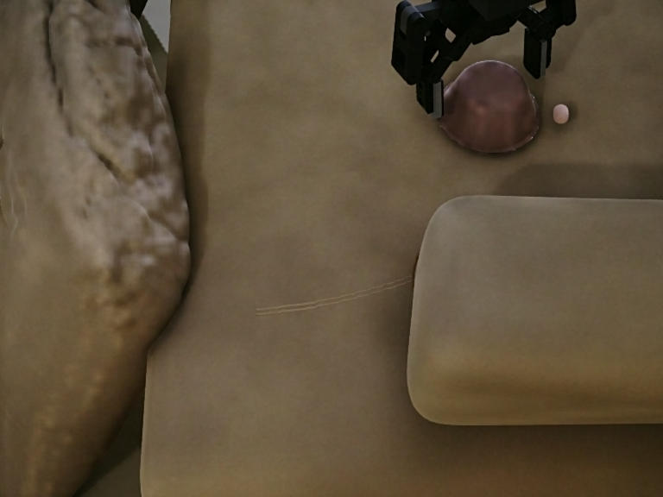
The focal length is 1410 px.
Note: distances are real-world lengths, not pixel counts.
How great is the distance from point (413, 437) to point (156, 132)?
1.012 ft

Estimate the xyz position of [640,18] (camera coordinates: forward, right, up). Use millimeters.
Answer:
(1187, 261, 194)

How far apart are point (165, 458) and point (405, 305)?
0.674 ft

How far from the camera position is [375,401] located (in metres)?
0.995

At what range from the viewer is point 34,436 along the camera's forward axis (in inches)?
46.74

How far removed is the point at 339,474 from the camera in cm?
97.7

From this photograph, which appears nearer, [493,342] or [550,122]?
[493,342]

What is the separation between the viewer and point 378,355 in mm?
1010

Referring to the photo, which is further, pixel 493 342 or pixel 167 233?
pixel 167 233

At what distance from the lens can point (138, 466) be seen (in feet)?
4.527

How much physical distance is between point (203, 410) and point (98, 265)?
13.5 cm

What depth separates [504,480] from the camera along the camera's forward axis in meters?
0.979

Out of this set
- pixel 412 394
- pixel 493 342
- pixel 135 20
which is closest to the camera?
pixel 493 342

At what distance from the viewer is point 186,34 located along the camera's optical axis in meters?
1.201

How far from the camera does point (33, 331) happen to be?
3.540ft

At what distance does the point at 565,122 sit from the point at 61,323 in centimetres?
42.7

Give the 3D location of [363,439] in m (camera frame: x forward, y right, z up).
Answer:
(0.984, 0.022, -0.134)

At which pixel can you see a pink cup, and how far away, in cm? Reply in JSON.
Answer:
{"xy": [511, 115], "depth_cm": 108.8}
